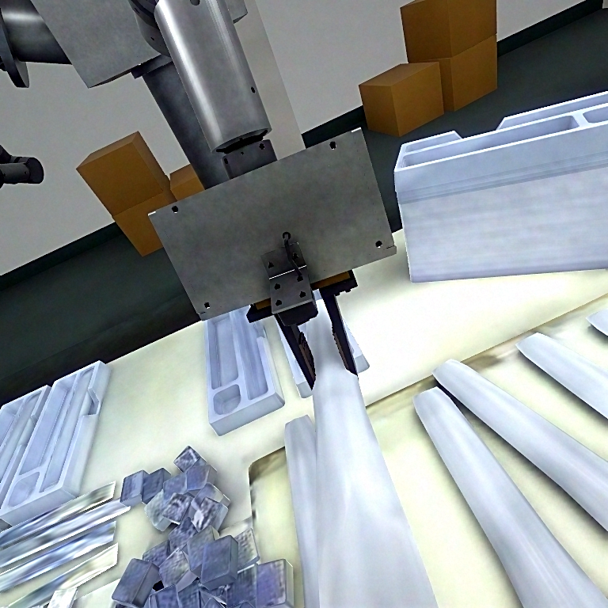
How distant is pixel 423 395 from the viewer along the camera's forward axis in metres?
0.35

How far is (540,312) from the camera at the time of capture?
1.387 ft

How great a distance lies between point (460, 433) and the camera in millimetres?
304

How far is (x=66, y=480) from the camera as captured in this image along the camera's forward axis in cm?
45.8

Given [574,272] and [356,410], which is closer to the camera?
[356,410]

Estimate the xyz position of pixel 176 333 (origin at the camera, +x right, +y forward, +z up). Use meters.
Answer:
(-0.236, 0.660, -0.055)

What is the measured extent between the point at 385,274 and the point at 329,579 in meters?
0.45

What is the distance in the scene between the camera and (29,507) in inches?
17.77

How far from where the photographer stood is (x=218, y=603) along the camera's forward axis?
0.948 ft

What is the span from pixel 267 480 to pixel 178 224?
0.27m

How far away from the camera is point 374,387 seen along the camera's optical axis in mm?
426

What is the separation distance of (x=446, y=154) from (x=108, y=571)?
0.61 meters

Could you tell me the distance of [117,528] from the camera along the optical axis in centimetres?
40.8

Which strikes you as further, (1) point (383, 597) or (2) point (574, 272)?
(2) point (574, 272)

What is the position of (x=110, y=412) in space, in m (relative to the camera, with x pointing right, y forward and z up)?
(-0.305, 0.561, -0.172)

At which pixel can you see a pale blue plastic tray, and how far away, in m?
[525, 150], 0.375 m

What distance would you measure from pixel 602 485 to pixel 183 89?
76.8 cm

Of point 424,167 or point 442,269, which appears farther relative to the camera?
point 442,269
